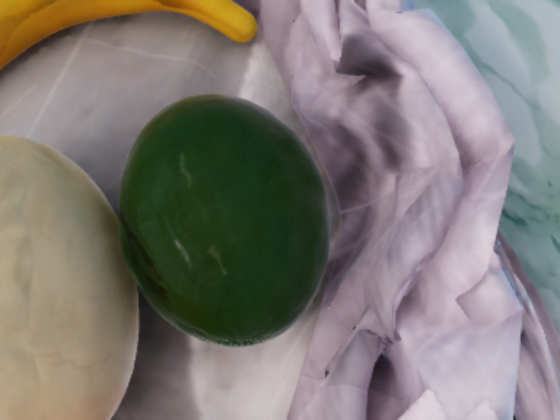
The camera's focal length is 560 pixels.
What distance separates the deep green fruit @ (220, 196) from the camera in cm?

approximately 13.1 cm

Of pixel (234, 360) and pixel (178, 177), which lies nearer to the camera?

pixel (178, 177)

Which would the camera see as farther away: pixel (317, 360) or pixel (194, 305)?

pixel (317, 360)

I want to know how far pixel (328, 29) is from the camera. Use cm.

approximately 18.0 cm

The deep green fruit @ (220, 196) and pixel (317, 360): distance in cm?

approximately 6.8 cm

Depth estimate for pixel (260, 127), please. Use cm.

approximately 14.6 cm

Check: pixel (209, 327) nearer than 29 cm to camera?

yes

